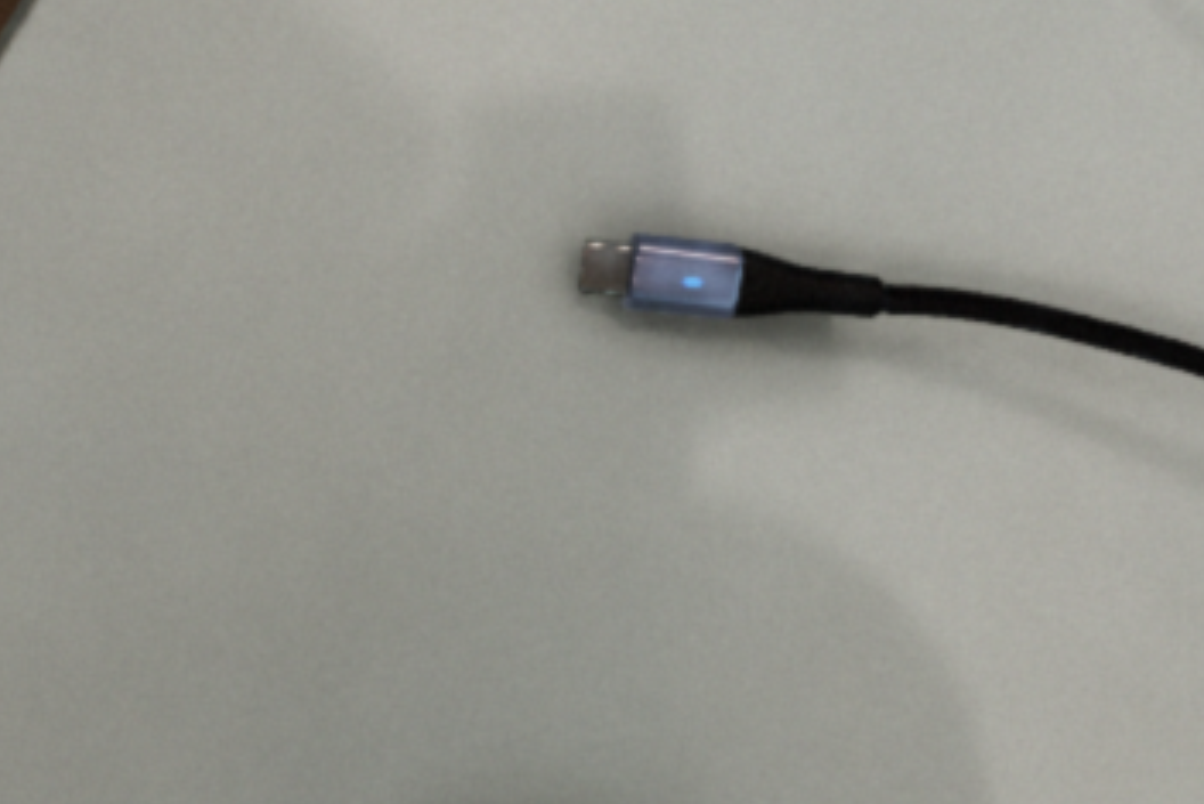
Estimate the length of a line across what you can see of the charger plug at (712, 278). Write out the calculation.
Real span ≈ 4.5 cm
Opposite edges: (582, 265), (885, 297)
Span in the image = √((885 − 582)² + (297 − 265)²) = 305 px
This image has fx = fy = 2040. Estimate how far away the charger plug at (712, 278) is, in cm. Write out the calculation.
Distance = focal length × real span ÷ span in the image = 2040 × 4.5 ÷ 305 = 30.1 cm
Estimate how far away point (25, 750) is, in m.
0.258
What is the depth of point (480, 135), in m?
0.290
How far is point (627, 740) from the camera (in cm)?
28.9
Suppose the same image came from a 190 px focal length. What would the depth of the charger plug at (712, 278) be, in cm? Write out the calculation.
Distance = focal length × real span ÷ span in the image = 190 × 4.5 ÷ 305 = 2.8 cm
